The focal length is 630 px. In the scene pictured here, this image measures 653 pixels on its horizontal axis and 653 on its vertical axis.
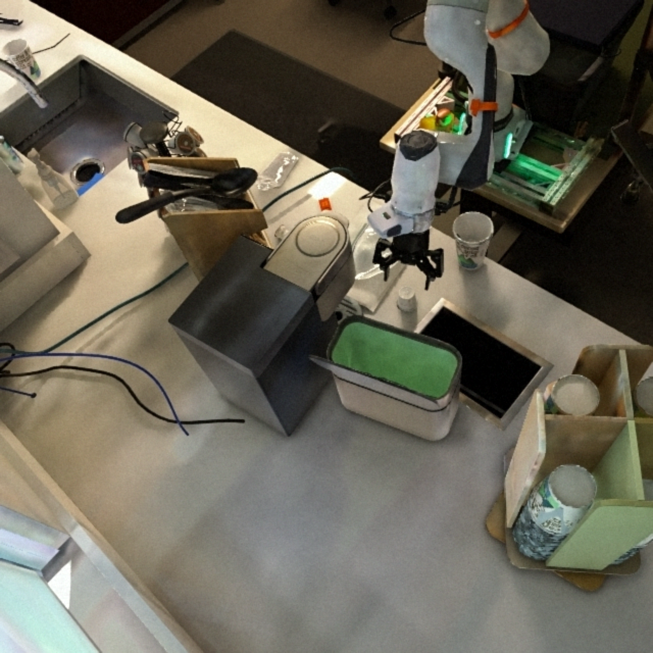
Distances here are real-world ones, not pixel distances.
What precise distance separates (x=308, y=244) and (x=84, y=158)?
1306 mm

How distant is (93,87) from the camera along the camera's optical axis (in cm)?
224.3

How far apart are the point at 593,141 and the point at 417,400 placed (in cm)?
106.9

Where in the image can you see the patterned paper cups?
[470,252]

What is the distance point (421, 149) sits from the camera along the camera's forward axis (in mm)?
1116

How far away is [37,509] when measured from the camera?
1.149m

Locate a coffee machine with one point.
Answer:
[251,335]

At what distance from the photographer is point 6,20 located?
2264 mm

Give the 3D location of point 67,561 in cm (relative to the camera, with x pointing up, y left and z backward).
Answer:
(-43.8, 48.1, -116.5)

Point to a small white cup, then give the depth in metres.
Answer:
(403,300), 1.416 metres

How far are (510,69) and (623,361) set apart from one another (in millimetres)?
892

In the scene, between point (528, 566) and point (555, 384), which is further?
point (528, 566)

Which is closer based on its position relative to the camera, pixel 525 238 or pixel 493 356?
pixel 493 356

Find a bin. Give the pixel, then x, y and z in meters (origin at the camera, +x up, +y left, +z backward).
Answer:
(360,358), at (-0.068, -0.072, -1.321)

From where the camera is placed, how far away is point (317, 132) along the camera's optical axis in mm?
2999

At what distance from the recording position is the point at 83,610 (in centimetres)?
111.7

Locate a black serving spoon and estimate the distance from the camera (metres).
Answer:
[234,178], 1.273 metres

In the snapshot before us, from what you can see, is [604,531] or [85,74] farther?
[85,74]

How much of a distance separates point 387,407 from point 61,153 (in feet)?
5.161

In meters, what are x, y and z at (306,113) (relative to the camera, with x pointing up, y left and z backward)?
(1.044, 0.098, -3.074)

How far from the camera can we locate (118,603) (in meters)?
1.114

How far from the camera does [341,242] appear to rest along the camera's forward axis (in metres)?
1.161
